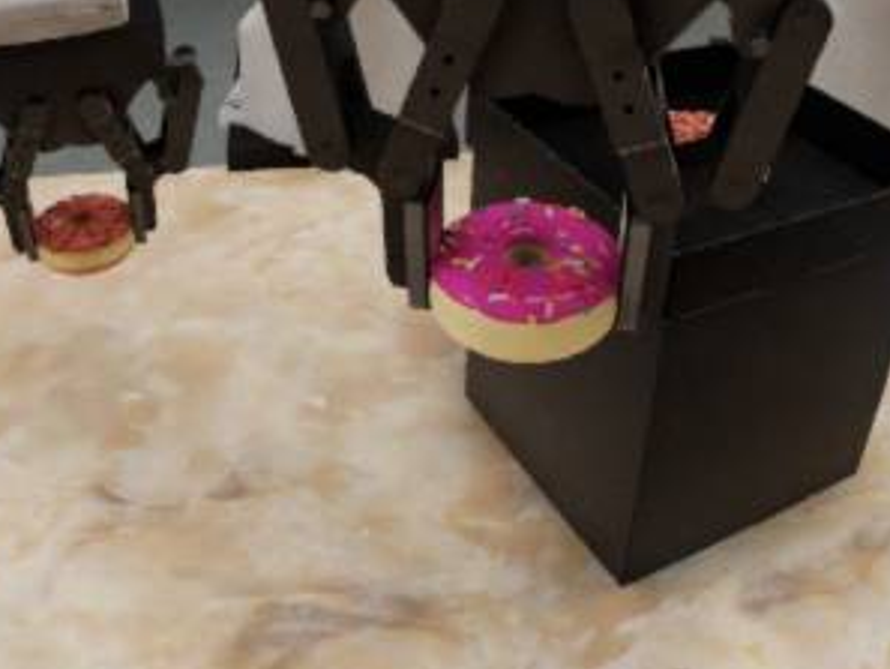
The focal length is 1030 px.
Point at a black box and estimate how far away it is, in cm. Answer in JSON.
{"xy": [654, 481], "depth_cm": 39.3}
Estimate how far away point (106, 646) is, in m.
0.361
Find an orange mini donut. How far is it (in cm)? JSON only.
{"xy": [85, 220], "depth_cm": 48.8}
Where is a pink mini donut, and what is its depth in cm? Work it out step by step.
Pixel: (528, 298)
Opposite edges: (432, 280), (617, 280)
Span in pixels = 617 − 432 = 185 px
True span ≈ 4.9 cm
Depth = focal length × true span / span in pixels = 1030 × 4.9 / 185 = 27.3 cm
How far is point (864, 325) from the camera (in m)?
0.426
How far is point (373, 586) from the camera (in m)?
0.410
